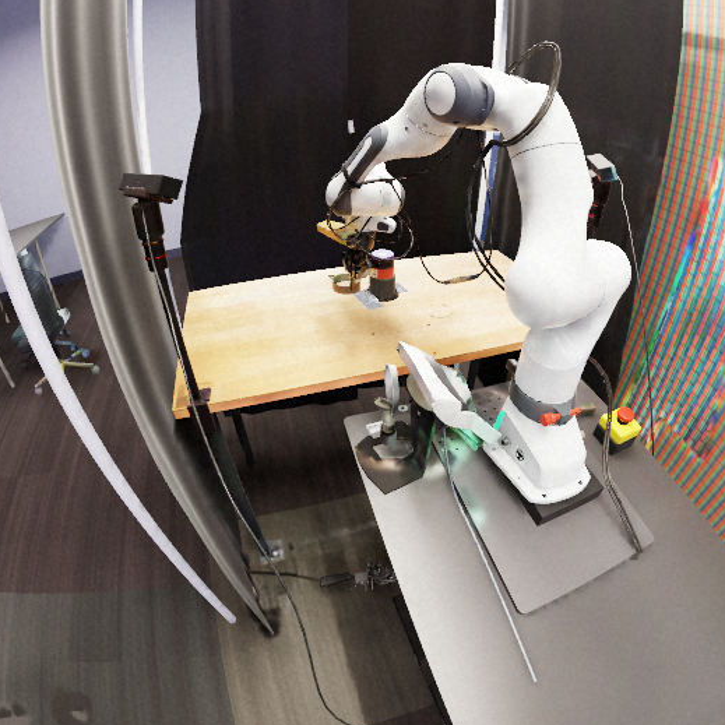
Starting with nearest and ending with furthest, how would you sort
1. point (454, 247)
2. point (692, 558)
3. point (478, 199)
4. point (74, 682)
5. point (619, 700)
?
point (619, 700)
point (692, 558)
point (74, 682)
point (478, 199)
point (454, 247)

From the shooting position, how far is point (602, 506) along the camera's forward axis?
2.067 ft

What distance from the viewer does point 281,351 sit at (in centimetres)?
101.7

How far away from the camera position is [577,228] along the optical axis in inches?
18.00

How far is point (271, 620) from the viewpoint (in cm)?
121.2

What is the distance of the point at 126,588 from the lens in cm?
124.5

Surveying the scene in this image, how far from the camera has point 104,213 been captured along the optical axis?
1.935ft

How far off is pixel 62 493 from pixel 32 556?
1.222ft

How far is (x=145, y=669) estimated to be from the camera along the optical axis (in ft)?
3.281

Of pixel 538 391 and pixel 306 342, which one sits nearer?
pixel 538 391

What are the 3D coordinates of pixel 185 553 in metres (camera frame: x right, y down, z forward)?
(-0.713, 0.768, 1.403)

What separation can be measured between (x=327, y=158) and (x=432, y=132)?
0.842 metres

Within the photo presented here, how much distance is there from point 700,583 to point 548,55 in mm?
1506

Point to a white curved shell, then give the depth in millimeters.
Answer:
(432, 383), 600 millimeters

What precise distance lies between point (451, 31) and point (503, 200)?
2.428 ft

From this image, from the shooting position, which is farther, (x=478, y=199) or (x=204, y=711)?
(x=478, y=199)

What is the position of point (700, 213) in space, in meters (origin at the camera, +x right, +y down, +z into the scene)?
(1.004, -0.439, 0.855)

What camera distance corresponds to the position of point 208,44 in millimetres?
964
